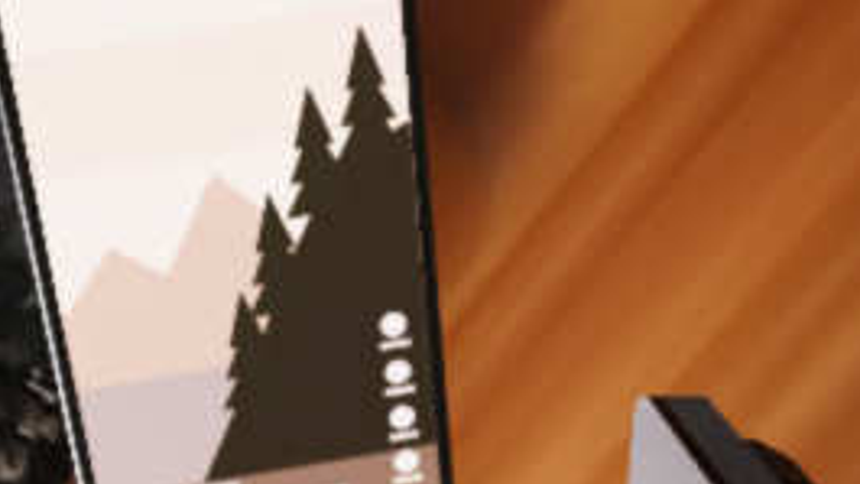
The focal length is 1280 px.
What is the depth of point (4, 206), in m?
0.274
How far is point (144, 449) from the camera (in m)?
0.266
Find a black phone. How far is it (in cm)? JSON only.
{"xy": [173, 235], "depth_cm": 24.8}
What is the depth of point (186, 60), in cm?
23.6
